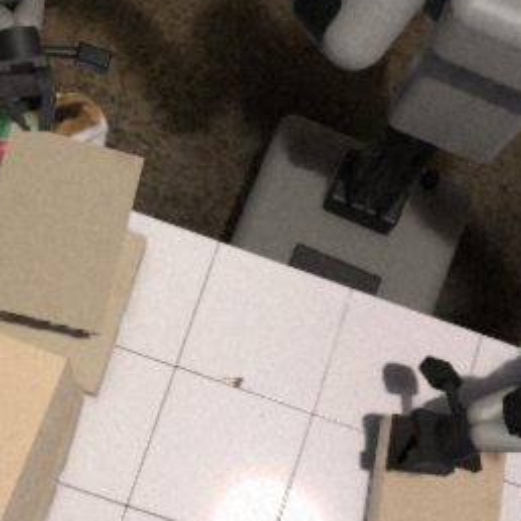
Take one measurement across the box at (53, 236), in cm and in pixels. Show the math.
Real size ≈ 22.2 cm
Opposite edges: (33, 319), (78, 139)
Apparent size = sqrt((78 - 33)^2 + (319 - 139)^2) = 186 px
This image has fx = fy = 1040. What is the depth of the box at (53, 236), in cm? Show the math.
Depth = focal length * real size / apparent size = 1040 * 22.2 / 186 = 124.1 cm
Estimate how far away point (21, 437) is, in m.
1.059
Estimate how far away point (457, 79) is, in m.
1.328
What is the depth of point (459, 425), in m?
1.224
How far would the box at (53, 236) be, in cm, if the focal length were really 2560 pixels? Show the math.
Depth = focal length * real size / apparent size = 2560 * 22.2 / 186 = 305.5 cm
